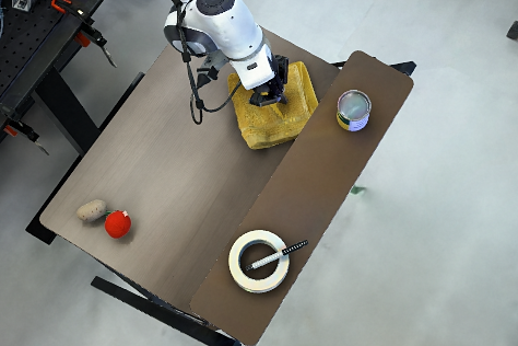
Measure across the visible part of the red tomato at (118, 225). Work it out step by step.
Physical size ≈ 5.7 cm
Opposite edges: (117, 210), (119, 238)
Size in pixels = √((119 - 117)² + (238 - 210)²) = 28 px
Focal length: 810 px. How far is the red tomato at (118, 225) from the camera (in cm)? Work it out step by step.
Depth = focal length · physical size / size in pixels = 810 · 5.7 / 28 = 164.9 cm
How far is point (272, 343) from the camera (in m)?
2.296
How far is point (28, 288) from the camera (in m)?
2.345
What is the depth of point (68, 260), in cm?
237.5
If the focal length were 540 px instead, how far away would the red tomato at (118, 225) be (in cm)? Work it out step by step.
Depth = focal length · physical size / size in pixels = 540 · 5.7 / 28 = 109.9 cm
